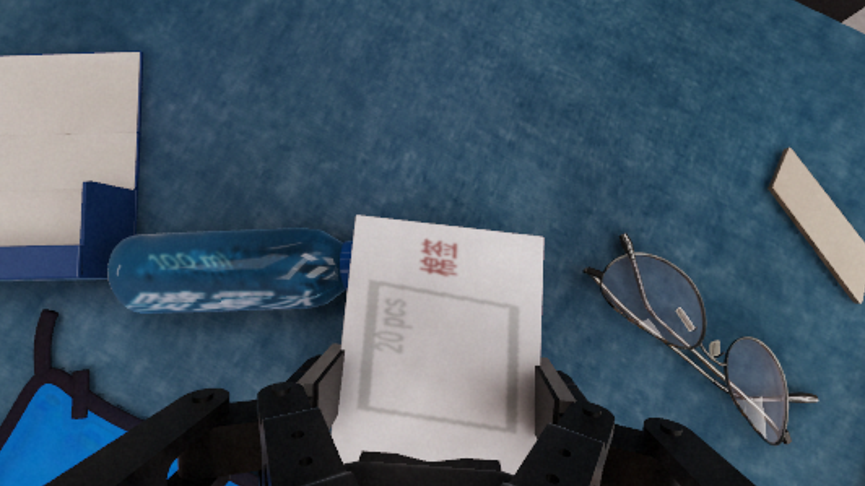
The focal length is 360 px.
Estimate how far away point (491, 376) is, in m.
0.131
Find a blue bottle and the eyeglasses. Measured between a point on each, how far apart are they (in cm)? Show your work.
Blue bottle: pixel (166, 278), depth ~ 16.9 cm
Eyeglasses: pixel (644, 303), depth ~ 18.6 cm
Difference across the image ~ 23.7 cm
Depth difference = 18.6 - 16.9 = 1.7 cm
Distance = sqrt(difference across the image**2 + depth difference**2) = sqrt(23.7**2 + 1.7**2) = 23.8 cm
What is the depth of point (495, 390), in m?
0.130
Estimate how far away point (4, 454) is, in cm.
20.4
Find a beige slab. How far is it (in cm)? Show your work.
Position in the image: (807, 208)
Edge pixels: (806, 238), (840, 213)
Apparent size = sqrt((840 - 806)**2 + (238 - 213)**2) = 42 px
True size ~ 2.4 cm
Distance = focal length * true size / apparent size = 360 * 2.4 / 42 = 20.6 cm
